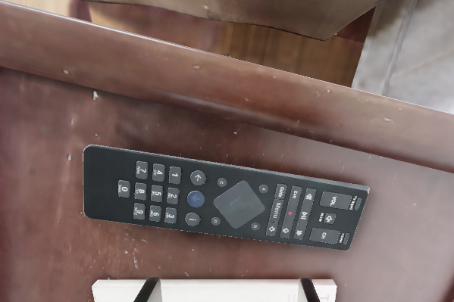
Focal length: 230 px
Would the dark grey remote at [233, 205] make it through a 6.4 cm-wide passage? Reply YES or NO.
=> YES
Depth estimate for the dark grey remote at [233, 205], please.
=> around 14.3 cm
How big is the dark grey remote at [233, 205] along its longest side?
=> around 17.1 cm
